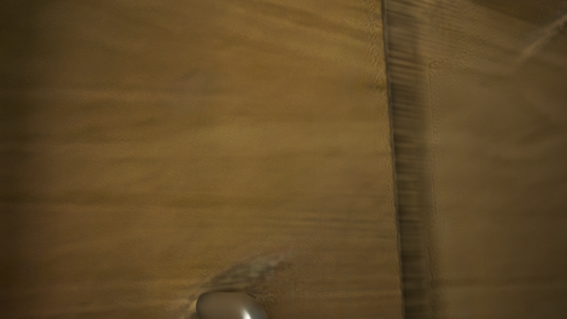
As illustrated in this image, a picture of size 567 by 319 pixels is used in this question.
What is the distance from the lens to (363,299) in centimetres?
20.0

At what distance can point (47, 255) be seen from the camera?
0.149 m

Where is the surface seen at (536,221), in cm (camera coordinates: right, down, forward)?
(11.2, 2.8, 26.5)

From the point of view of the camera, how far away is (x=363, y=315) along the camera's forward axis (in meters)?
0.199

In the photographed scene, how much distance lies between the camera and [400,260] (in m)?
0.220

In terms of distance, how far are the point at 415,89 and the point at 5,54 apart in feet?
0.494

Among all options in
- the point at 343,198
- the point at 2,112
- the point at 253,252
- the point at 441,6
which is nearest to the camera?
the point at 2,112

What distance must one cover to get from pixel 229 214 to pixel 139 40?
2.25 inches

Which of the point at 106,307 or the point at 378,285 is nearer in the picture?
the point at 106,307

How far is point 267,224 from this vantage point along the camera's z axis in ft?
0.607

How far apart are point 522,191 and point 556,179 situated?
1.07 inches

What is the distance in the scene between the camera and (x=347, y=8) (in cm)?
21.9

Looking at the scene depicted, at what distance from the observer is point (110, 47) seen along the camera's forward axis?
0.168 m

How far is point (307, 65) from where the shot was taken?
204mm

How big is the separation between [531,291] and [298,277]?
0.123 m

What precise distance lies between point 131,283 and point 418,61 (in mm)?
146

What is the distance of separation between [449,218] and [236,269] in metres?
0.100

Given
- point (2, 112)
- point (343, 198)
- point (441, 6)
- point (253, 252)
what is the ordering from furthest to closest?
point (441, 6) > point (343, 198) > point (253, 252) > point (2, 112)

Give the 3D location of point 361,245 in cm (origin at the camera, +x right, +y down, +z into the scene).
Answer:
(2.7, 2.9, 20.3)

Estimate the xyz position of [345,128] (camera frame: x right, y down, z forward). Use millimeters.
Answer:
(22, -11, 208)

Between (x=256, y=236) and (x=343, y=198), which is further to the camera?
(x=343, y=198)

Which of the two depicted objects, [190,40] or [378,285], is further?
[378,285]

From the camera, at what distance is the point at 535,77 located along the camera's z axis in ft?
0.930
